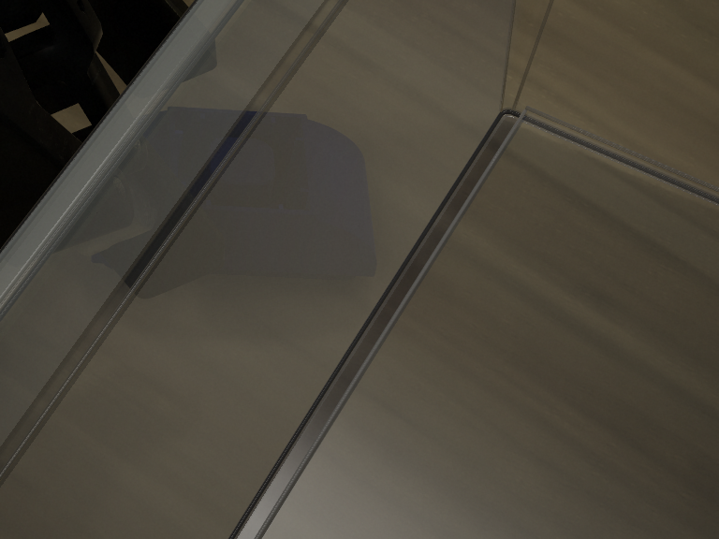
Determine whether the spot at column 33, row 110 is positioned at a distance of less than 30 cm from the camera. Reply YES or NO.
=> NO
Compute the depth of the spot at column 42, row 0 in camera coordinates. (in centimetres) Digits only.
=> 55.2
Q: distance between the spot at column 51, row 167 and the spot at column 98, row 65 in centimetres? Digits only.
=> 4.3
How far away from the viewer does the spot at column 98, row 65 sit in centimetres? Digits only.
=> 56.8
